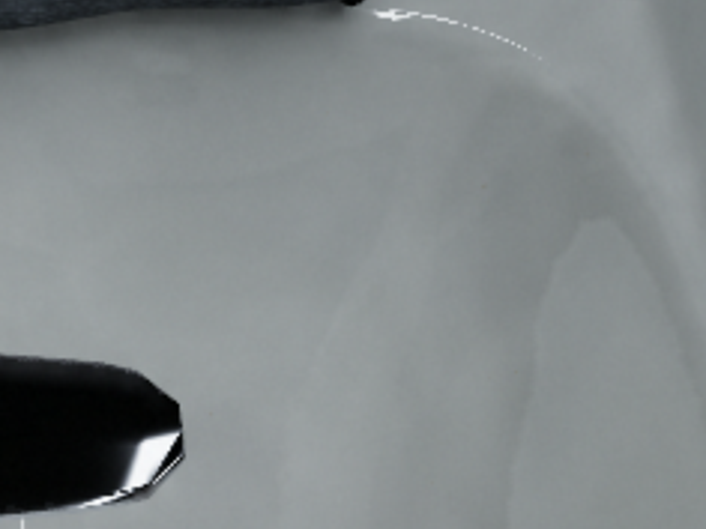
camera-to-pixel (270,524) distance	59.9 centimetres
pixel (240,524) depth from viewpoint	59.7 centimetres
pixel (318,37) camera depth	58.7 centimetres
pixel (641,19) distance from lens	62.6 centimetres
dist pixel (501,354) to pixel (240,524)	11.3 centimetres
distance from pixel (270,524) to pixel (387,258)	10.7 centimetres
